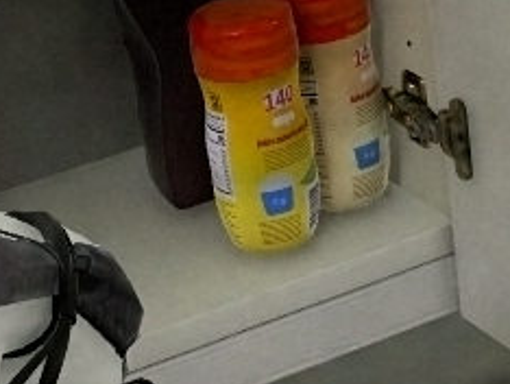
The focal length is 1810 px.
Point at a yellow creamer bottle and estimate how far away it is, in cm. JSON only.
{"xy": [260, 160], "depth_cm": 124.8}
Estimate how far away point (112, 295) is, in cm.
65.1
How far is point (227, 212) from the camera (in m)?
1.28
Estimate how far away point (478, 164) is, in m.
1.23
